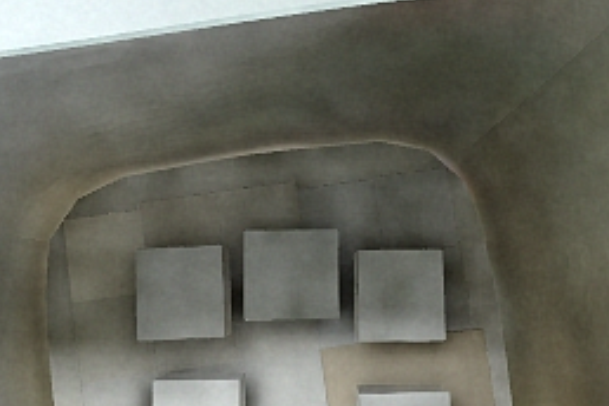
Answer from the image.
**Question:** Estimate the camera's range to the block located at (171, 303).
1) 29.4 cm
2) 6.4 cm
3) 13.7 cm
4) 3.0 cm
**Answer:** 1)

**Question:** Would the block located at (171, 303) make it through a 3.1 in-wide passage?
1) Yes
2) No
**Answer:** 1)

